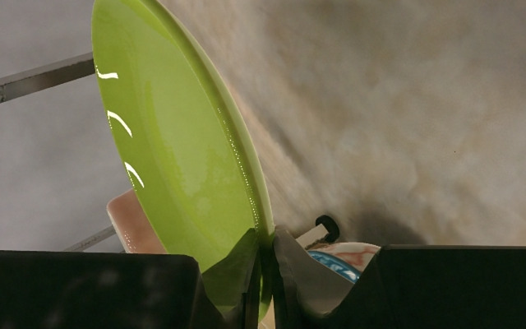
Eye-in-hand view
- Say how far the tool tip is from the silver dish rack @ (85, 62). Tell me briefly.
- The separation between the fingertips and the silver dish rack @ (85, 62) measures 30.6 cm.
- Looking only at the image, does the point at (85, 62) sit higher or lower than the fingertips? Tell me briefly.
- In the image, the point at (85, 62) appears higher than the fingertips.
